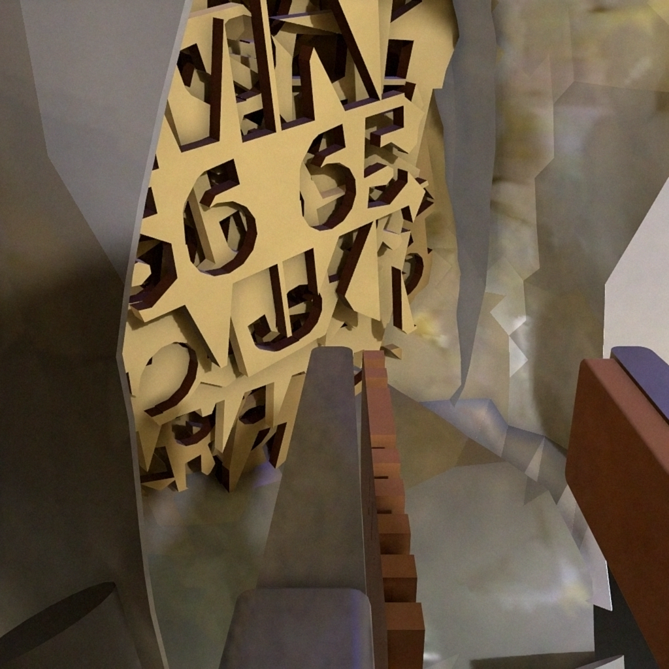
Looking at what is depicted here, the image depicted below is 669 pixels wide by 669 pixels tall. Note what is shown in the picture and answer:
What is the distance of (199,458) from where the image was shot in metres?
0.181

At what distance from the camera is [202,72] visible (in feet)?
0.403

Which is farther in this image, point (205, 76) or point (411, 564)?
point (205, 76)

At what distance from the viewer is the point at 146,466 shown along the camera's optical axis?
0.159m

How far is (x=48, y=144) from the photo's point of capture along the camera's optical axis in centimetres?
3.9

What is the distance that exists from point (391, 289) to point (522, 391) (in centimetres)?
5.1

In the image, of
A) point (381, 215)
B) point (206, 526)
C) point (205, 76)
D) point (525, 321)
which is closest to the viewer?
point (205, 76)

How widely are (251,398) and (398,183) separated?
6.7 cm

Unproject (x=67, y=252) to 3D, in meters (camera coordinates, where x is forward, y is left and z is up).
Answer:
(0.043, 0.015, 0.005)

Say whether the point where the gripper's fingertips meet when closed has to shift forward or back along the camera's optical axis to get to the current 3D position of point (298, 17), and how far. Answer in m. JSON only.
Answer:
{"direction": "forward", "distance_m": 0.061}

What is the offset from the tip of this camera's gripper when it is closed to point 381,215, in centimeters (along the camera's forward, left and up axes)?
(8.5, 0.4, 3.4)

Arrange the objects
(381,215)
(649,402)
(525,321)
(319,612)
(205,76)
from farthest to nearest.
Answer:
(525,321), (381,215), (205,76), (649,402), (319,612)

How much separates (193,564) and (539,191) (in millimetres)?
122

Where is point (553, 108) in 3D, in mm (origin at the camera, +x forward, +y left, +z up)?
(176, -51, 53)

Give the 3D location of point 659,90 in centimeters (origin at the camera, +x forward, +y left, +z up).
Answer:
(15.3, -6.6, 5.0)

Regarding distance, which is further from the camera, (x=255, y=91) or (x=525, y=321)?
(x=525, y=321)

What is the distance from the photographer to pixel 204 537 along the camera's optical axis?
179mm

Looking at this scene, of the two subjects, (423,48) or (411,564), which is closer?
(411,564)

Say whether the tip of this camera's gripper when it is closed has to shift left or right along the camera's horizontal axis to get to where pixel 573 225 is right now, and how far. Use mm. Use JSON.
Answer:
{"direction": "right", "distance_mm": 43}

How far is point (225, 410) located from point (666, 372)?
4.57 inches

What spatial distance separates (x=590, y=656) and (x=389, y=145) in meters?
0.128

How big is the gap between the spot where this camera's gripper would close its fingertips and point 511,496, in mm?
120

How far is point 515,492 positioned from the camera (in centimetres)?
18.8

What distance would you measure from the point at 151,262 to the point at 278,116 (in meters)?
0.038

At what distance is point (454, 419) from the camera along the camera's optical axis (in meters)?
0.221

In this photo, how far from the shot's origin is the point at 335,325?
182 mm

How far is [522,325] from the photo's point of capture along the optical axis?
209mm
